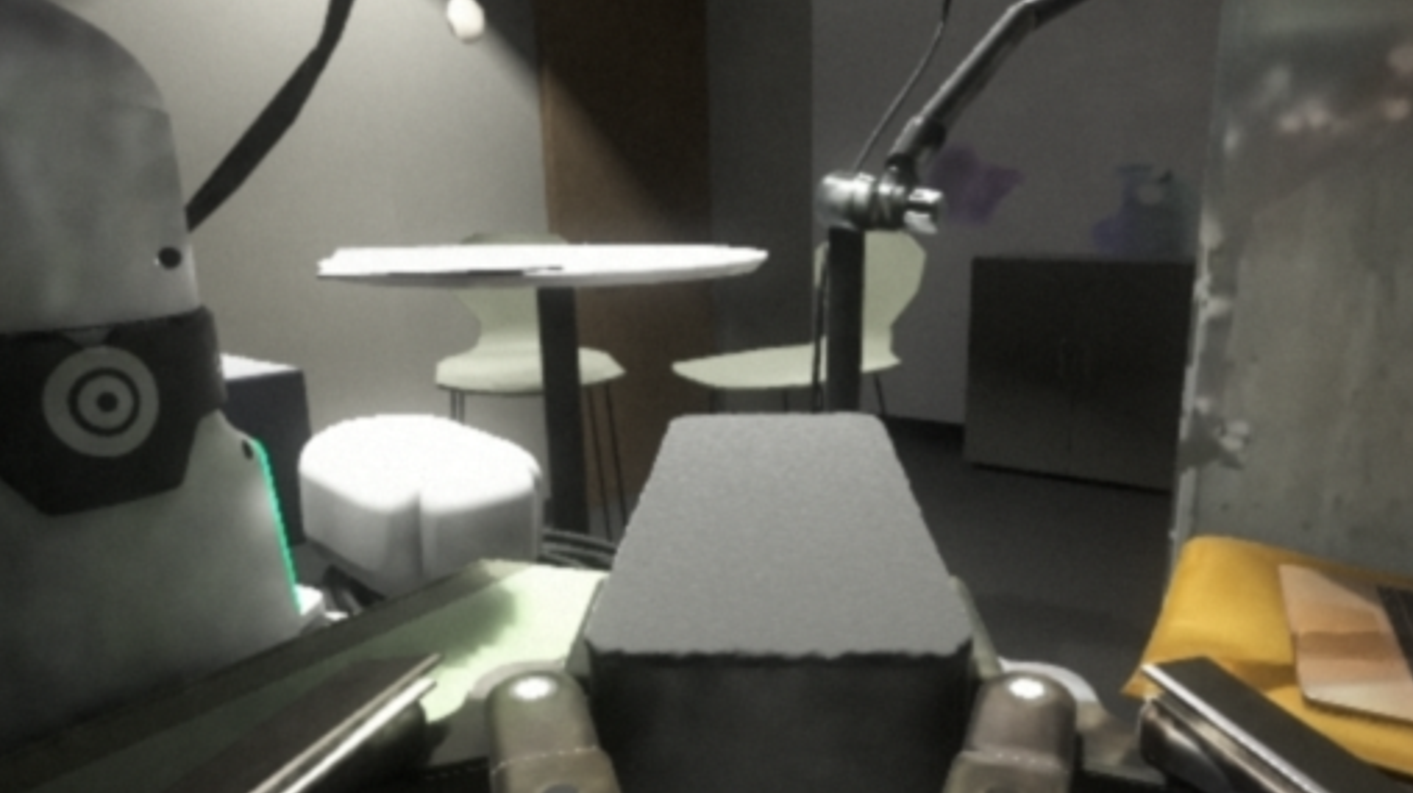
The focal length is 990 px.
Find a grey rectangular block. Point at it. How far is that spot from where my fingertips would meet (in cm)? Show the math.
Where the fingertips would meet: pixel (779, 622), depth ~ 17.2 cm
Grey rectangular block: pixel (719, 649), depth ~ 12.4 cm
Forward = object depth - fingertip depth = 12.4 - 17.2 = -4.8 cm
Right of the fingertips ~ -0.8 cm
Down from the fingertips ~ -0.4 cm
Distance = sqrt(forward**2 + right**2 + down**2) = sqrt((-4.8)**2 + (-0.8)**2 + (-0.4)**2) = 4.9 cm
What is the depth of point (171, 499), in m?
0.33
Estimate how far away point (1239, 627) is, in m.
1.01
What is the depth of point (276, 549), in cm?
39.7
